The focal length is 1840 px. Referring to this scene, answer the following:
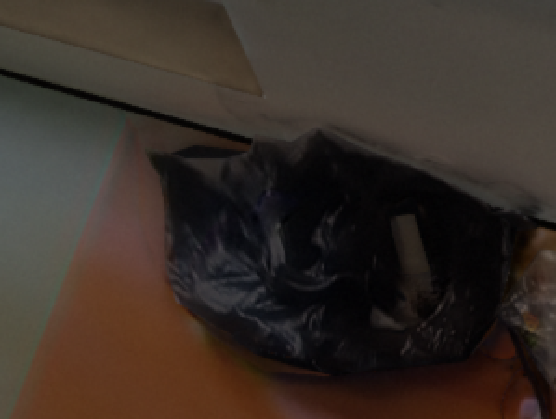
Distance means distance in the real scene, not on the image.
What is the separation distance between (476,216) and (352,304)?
0.486 feet

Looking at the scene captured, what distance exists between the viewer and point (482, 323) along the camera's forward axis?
174.3cm

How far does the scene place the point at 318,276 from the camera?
1.759m

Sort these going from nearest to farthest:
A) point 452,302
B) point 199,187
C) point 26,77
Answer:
point 452,302 < point 199,187 < point 26,77

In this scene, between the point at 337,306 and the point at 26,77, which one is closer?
the point at 337,306

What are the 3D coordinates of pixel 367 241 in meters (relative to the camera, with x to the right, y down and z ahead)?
(0.086, 0.030, 1.779)

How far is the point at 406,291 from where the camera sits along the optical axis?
176.1 cm

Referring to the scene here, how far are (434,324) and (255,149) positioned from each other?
25.8 cm

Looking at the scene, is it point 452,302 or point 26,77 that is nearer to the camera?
point 452,302

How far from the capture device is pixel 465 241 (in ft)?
5.807

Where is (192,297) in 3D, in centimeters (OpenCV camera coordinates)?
(-8.5, 8.7, 182.8)

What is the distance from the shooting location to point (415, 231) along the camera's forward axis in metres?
1.774

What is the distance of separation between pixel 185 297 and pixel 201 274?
0.104 feet

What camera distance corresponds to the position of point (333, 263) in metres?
1.763

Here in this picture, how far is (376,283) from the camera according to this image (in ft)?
5.799

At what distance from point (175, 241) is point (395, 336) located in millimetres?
253

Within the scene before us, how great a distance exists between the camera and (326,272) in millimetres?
1760
